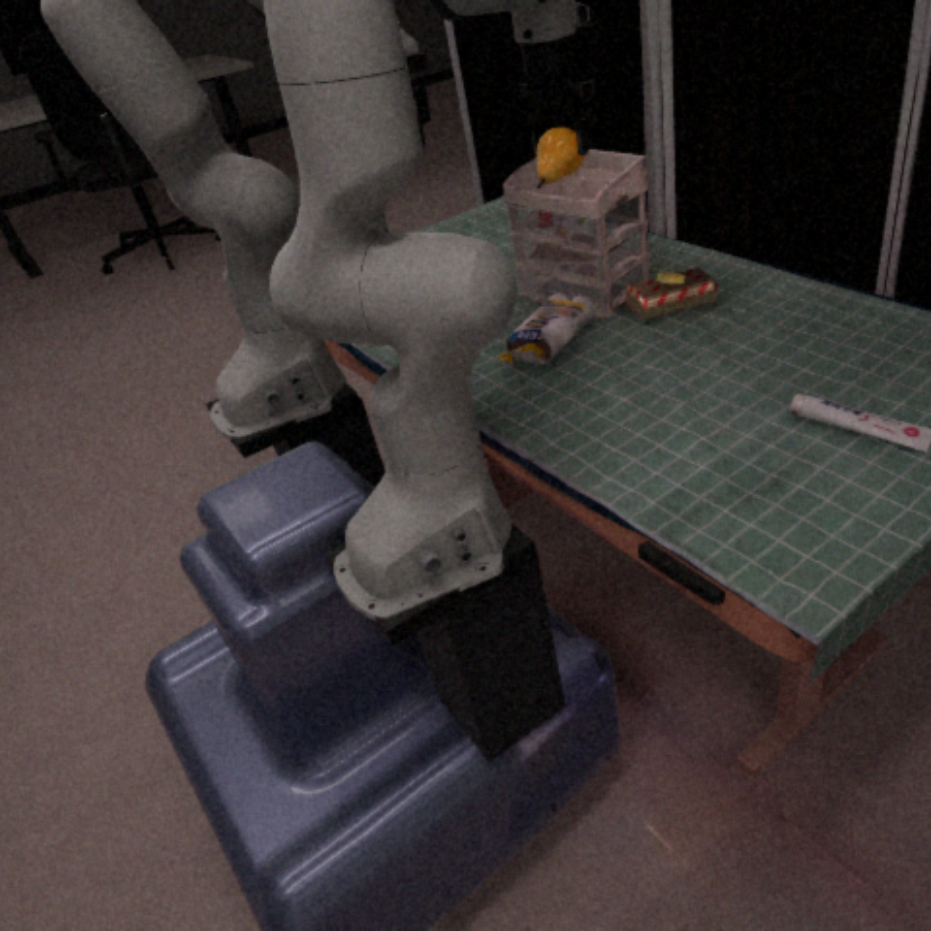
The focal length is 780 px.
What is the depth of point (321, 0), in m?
0.594
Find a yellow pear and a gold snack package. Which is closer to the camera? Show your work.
Yellow pear: pixel (553, 165), depth: about 119.4 cm
Gold snack package: pixel (689, 295), depth: about 138.1 cm
Depths: 119.4 < 138.1
Closer to the camera: yellow pear
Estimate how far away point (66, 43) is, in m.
0.900
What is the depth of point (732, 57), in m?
1.492
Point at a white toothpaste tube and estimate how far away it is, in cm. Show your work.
Pixel: (897, 429)
Endpoints: (801, 405), (930, 440)
Size in pixels = sqrt((930 - 801)^2 + (440 - 405)^2) = 134 px
True size: about 17.1 cm
Distance from the camera = focal length * true size / size in pixels = 780 * 17.1 / 134 = 99.5 cm
